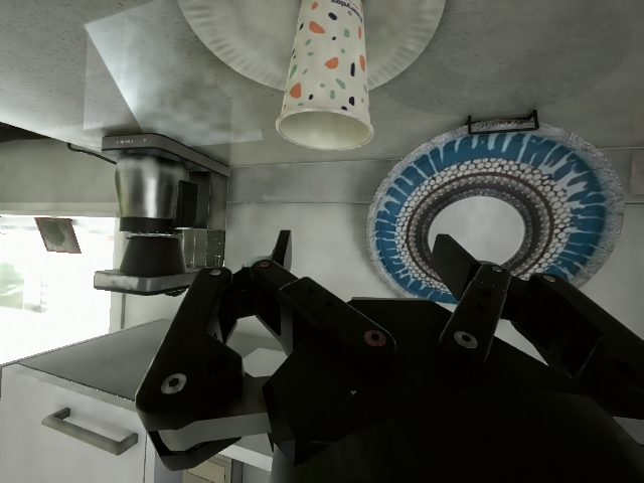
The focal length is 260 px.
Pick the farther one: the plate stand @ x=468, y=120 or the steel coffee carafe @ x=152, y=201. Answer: The steel coffee carafe
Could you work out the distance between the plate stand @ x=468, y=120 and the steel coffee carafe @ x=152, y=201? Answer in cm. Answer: 64.1 cm
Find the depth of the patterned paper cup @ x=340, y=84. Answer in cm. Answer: 20.0 cm
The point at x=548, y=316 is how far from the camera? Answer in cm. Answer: 11.0 cm
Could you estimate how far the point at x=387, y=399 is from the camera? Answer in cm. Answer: 6.1 cm
